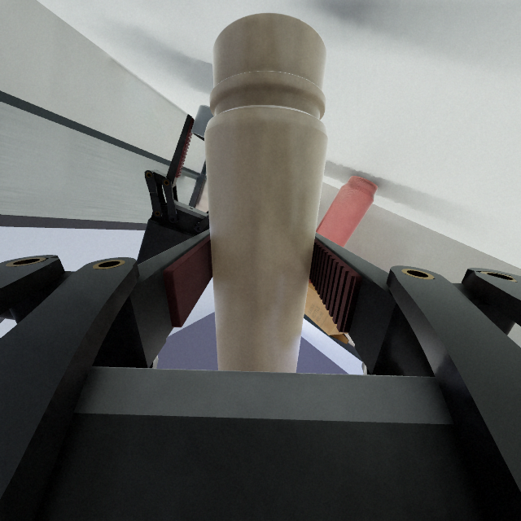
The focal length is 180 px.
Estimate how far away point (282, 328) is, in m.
0.092
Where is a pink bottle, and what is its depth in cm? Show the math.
Location: (362, 193)
Opposite edges: (332, 200), (362, 218)
Size in pixels = √((362 − 332)² + (218 − 200)²) = 35 px
Real size ≈ 5.6 cm
Distance = focal length × real size / size in pixels = 180 × 5.6 / 35 = 28.8 cm
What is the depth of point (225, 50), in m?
0.062
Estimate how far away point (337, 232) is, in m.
0.300
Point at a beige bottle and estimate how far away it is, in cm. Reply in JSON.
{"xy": [276, 102], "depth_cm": 6.2}
